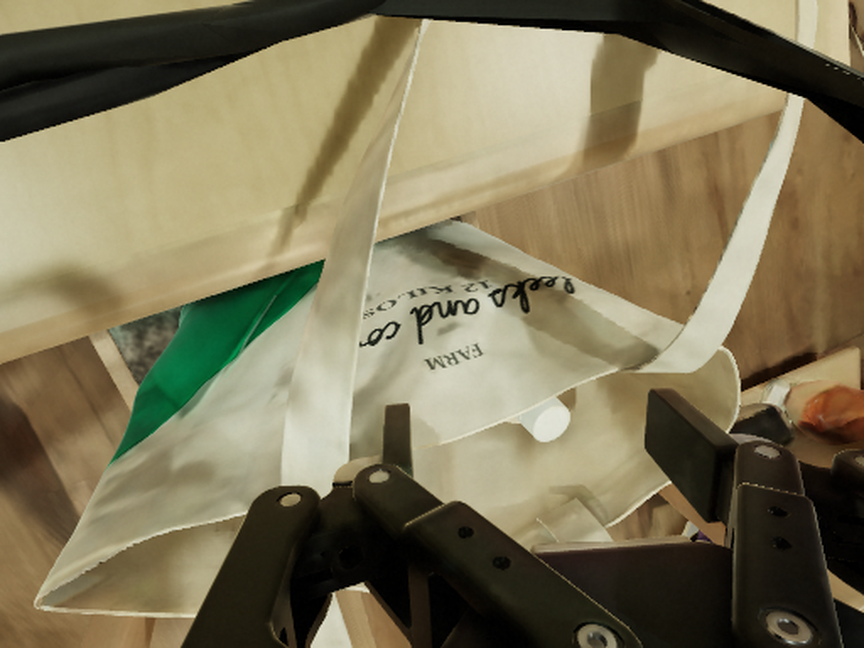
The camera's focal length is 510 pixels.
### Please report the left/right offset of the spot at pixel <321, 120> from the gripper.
7.6 cm left.

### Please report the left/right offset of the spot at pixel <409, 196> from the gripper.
3.6 cm left.

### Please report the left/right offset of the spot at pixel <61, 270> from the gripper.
18.8 cm left.

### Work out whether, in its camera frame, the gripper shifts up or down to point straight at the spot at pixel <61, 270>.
Up.

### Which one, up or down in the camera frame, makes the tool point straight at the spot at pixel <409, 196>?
Up.

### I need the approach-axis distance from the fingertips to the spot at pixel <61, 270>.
7.7 cm.

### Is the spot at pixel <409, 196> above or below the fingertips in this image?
Above.

